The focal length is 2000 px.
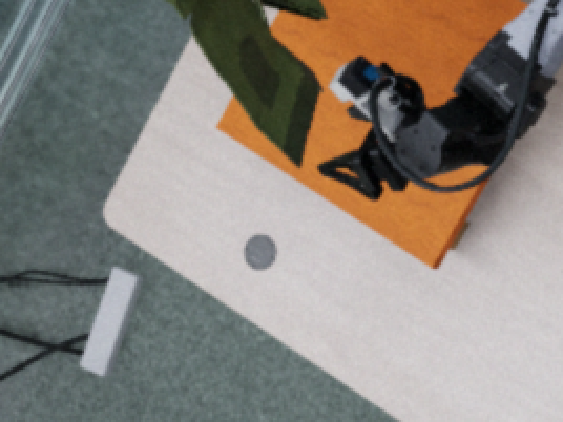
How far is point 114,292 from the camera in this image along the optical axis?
3.503 metres

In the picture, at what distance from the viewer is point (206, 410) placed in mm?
3440

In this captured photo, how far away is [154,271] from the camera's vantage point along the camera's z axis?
350.5cm

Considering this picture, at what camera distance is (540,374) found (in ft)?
8.181

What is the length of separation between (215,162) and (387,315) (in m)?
0.332

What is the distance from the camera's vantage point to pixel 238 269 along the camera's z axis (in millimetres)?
2697

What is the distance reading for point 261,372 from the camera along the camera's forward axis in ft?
11.146

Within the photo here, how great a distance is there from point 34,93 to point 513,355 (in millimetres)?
1409

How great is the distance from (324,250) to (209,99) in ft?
0.900

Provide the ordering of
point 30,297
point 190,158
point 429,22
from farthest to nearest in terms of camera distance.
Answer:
point 30,297, point 190,158, point 429,22

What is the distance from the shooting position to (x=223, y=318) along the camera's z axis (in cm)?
343.7

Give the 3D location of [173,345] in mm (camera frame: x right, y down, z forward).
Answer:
(-188, 234, 3478)

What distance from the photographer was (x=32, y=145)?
3.638 m

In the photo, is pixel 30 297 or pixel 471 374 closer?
pixel 471 374

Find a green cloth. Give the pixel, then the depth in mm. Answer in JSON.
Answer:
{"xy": [274, 68], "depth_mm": 2319}

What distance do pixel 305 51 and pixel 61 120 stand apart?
1129 mm

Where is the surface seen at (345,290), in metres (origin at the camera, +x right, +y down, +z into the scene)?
(0.084, 0.105, 2.623)

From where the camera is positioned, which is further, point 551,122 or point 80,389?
point 80,389
